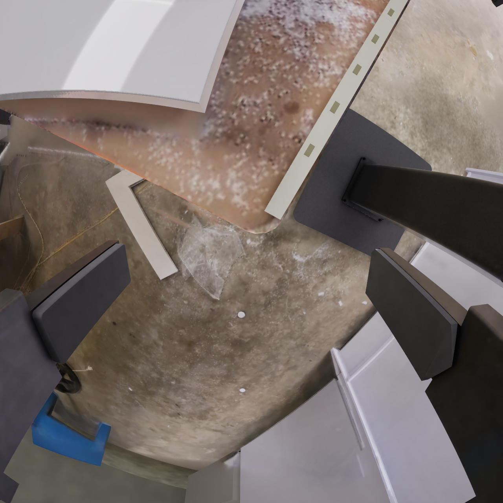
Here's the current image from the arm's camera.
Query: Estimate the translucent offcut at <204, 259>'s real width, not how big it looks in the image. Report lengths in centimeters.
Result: 23.1 cm.
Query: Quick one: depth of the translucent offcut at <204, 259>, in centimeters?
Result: 102.8 cm.
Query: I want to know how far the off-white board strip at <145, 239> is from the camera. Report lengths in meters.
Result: 0.961 m.
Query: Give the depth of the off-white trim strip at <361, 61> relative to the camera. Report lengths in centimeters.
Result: 13.7 cm.
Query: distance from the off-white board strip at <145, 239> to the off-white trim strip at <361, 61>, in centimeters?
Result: 97.0 cm.
